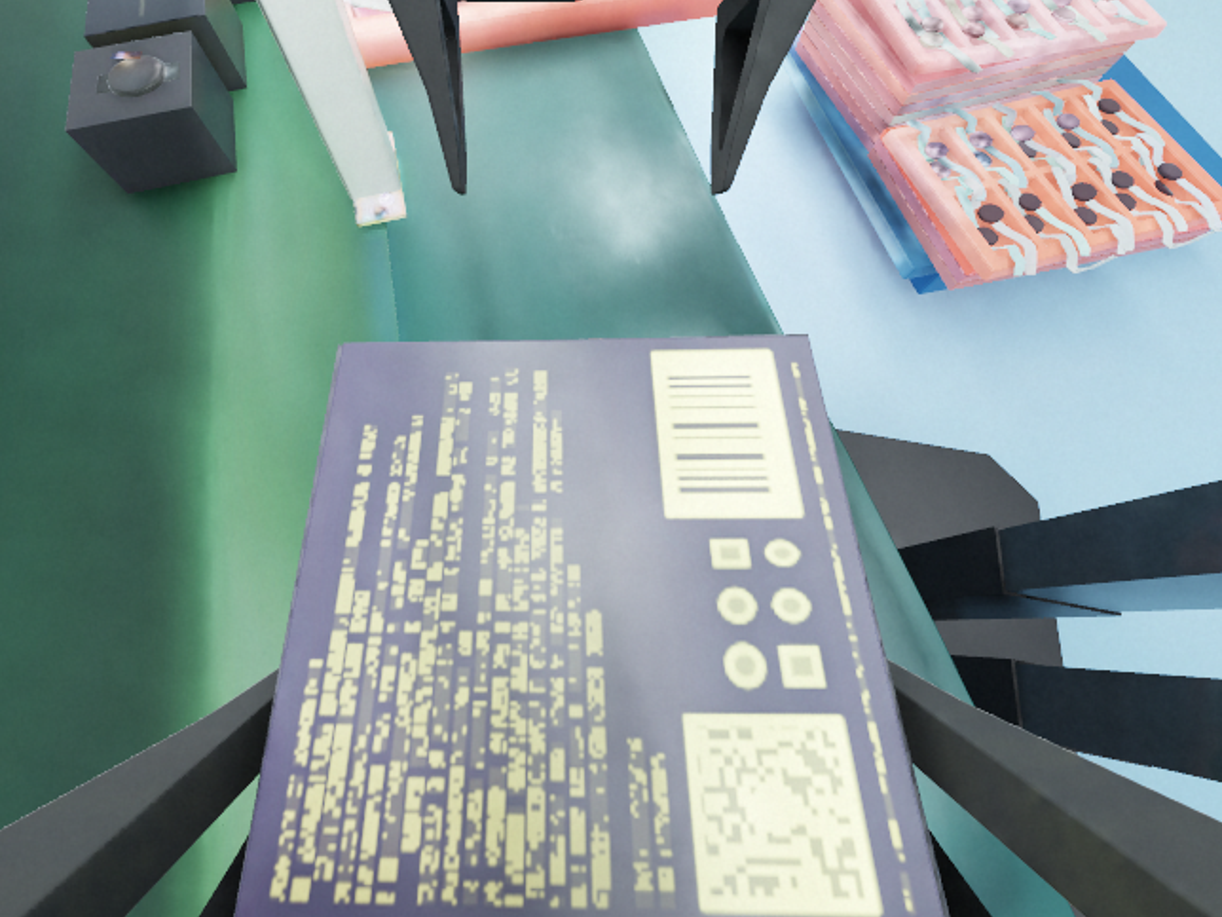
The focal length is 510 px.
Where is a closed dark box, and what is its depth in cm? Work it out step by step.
Position in the image: (526, 686)
Opposite edges: (288, 636), (882, 651)
Apparent size = sqrt((882 - 288)^2 + (651 - 636)^2) = 594 px
True size ≈ 8.9 cm
Distance = focal length * true size / apparent size = 510 * 8.9 / 594 = 7.6 cm
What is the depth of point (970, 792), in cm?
6.5
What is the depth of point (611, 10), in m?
0.467
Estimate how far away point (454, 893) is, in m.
0.066
